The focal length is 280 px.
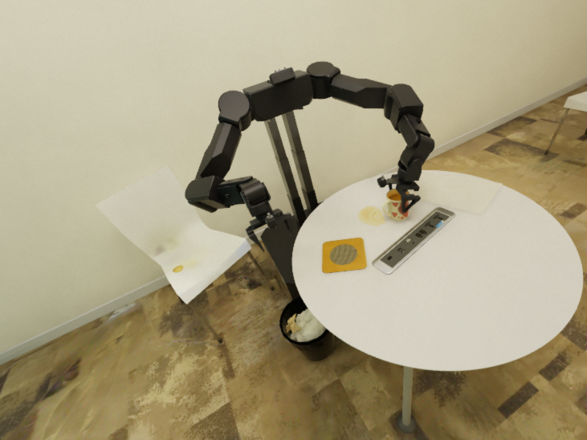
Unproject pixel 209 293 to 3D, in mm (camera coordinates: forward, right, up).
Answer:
(2007, -575, -523)

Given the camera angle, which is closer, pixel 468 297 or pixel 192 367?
pixel 468 297

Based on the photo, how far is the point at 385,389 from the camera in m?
1.24

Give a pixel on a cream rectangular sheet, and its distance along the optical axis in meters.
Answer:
(461, 194), 1.046 meters

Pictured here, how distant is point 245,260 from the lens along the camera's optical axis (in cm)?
217.3

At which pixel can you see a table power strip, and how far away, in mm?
[422, 231], 952 mm

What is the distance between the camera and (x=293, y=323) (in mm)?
1377

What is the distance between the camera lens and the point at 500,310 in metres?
0.68

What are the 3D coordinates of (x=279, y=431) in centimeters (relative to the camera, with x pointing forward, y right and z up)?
(123.5, -5.6, -95.7)

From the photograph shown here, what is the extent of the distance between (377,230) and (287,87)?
2.191 feet

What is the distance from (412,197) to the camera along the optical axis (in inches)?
36.31

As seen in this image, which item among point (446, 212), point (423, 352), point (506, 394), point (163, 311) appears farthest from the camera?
point (163, 311)

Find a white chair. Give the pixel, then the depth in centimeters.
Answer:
[156, 209], 172.0 centimeters

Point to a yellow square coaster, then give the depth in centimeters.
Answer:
(348, 254), 96.3 centimeters

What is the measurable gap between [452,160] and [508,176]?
0.48m

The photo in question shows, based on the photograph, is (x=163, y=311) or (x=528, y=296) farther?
(x=163, y=311)

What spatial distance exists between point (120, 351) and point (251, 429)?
3.471 feet

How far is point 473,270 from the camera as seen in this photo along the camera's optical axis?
0.79m

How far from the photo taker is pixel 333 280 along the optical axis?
899 mm

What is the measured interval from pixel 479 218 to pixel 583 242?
122.6 centimetres

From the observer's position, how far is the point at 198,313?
1.53 m
